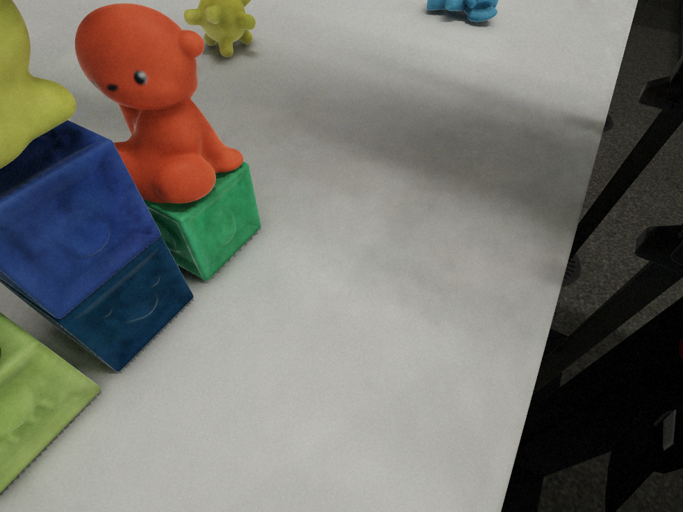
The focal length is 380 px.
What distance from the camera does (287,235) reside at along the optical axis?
0.254 m

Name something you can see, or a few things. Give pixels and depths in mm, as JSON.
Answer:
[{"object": "yellow spiky toy", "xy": [231, 18], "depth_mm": 387}, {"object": "orange toy", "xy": [173, 162], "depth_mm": 177}, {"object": "dark blue block", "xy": [124, 331], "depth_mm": 186}]

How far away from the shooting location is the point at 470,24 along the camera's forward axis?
19.35 inches

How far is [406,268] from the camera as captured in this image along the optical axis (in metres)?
0.240

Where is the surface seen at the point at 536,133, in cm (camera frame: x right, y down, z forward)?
(17.4, -10.9, 33.9)

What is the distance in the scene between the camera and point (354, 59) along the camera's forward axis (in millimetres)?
420

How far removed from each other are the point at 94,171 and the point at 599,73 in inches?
19.50

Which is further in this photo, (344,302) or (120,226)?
(344,302)

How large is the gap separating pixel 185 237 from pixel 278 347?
7.7 centimetres

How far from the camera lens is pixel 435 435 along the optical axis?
0.585ft

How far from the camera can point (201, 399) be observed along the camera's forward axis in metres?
0.185

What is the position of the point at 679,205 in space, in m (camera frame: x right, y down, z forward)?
(1.095, -0.164, 1.230)

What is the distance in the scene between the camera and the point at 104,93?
0.161 meters

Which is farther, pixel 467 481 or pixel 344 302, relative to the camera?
pixel 344 302

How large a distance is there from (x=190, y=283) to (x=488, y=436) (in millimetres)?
182

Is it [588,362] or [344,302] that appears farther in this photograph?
[588,362]

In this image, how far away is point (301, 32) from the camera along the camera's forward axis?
1.511 feet

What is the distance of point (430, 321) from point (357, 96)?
0.822 ft
